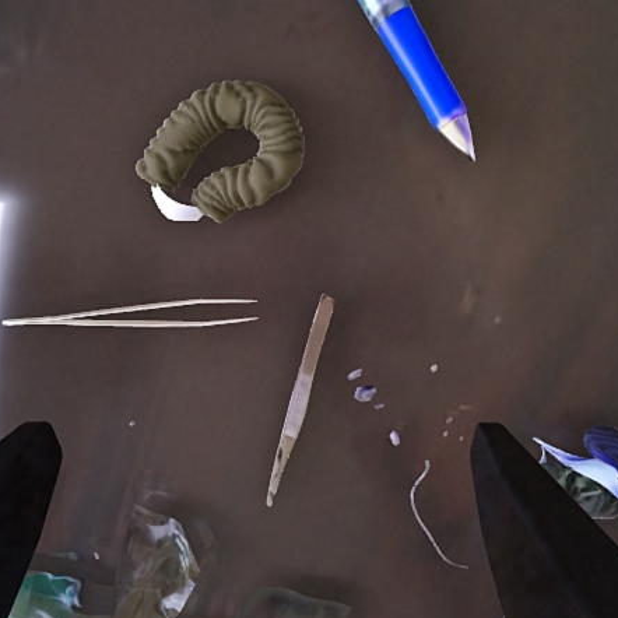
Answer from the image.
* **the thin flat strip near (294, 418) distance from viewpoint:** 21.9 cm.
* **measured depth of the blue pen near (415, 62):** 18.6 cm.
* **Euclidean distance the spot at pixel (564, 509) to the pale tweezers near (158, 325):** 16.6 cm.
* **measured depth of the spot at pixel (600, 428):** 21.6 cm.
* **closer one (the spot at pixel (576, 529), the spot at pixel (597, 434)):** The spot at pixel (576, 529).
